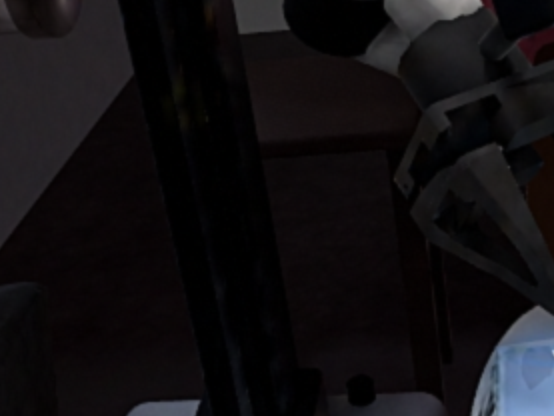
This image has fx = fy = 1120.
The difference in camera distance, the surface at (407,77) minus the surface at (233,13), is -720 millimeters.
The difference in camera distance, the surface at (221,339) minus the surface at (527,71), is 867 millimeters.
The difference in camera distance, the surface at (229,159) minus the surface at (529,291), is 747 millimeters.
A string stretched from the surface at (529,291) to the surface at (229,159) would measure 771 millimeters.
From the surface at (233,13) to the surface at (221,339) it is 398 millimeters.
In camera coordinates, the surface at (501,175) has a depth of 484 millimeters.
